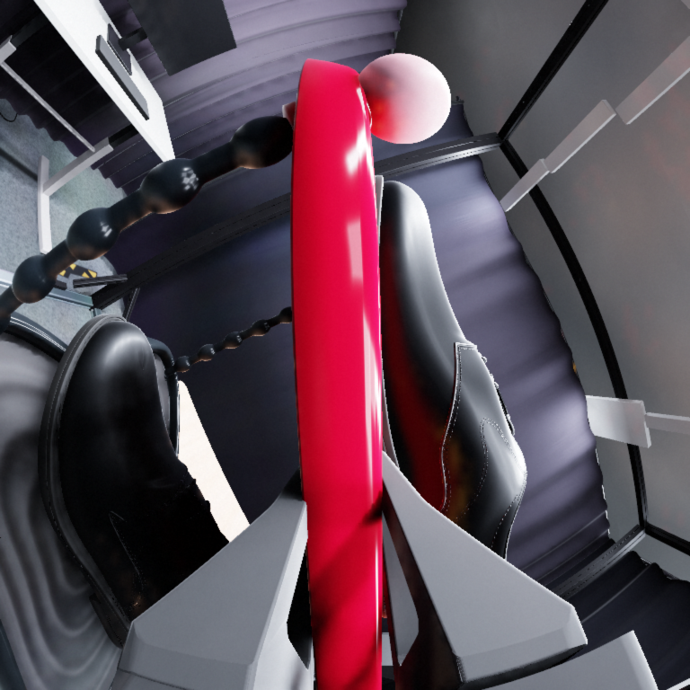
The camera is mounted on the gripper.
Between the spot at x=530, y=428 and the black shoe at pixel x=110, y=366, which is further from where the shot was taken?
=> spot at x=530, y=428
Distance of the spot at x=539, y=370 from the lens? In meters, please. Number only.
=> 1.67
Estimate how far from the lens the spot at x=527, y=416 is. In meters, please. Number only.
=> 1.67
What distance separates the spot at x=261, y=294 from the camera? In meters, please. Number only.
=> 1.74
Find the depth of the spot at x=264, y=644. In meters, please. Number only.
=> 0.03
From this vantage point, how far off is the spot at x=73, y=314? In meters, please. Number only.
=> 1.28
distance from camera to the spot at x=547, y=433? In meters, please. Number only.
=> 1.67
